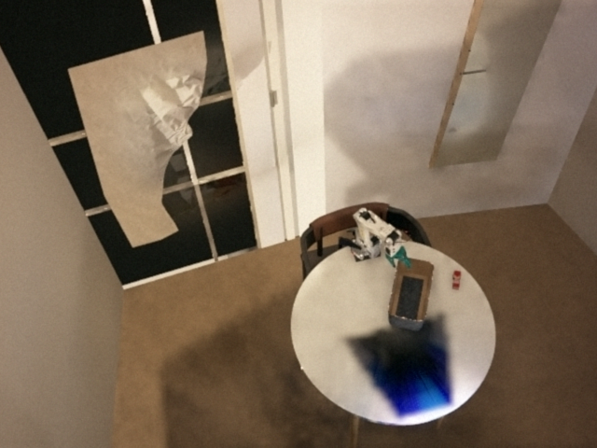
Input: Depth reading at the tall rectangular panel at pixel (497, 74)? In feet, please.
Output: 9.3ft
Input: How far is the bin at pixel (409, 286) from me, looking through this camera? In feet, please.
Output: 8.5ft
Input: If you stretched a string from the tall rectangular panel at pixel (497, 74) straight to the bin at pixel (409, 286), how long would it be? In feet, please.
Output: 3.1ft
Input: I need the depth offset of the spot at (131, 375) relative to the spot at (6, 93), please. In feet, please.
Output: 3.4ft
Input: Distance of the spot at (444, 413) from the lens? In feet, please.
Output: 7.6ft
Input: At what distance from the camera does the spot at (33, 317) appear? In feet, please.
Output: 7.5ft
